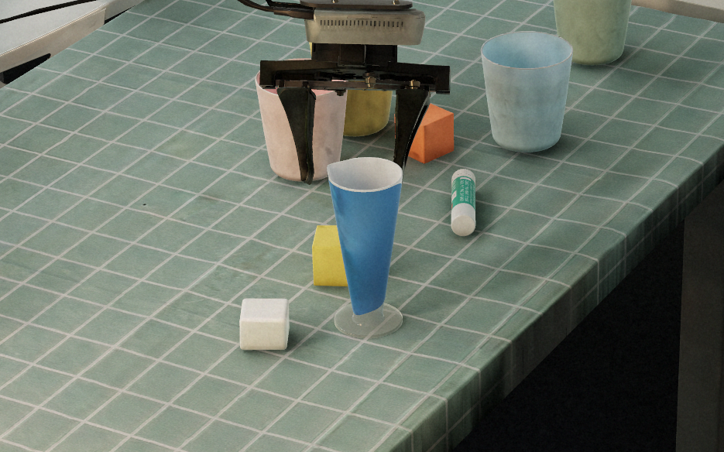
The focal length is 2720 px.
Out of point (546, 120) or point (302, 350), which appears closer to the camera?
point (302, 350)

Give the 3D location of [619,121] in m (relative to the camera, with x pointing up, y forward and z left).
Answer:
(0.088, 2.308, -0.219)

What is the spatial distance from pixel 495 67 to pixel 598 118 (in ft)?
0.452

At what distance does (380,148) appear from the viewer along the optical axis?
7.450 ft

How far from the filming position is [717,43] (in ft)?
8.020

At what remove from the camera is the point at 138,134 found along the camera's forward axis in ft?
7.566

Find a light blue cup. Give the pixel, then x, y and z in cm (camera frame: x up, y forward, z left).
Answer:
[523,68], at (12.8, 220.8, -13.1)

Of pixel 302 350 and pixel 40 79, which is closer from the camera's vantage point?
pixel 302 350

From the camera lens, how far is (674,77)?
2.383m

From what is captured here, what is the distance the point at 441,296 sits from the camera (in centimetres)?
204.9

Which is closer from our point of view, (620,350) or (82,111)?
(82,111)

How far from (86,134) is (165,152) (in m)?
0.080

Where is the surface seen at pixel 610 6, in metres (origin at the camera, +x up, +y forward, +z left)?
(0.191, 2.371, -0.217)

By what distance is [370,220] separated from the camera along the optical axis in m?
1.955

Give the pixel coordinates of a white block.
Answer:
(265, 333)

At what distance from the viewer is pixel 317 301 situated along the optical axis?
204.7 cm

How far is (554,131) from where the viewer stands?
2.254 m

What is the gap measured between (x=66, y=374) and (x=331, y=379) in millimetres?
191

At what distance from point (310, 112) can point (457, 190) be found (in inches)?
6.54
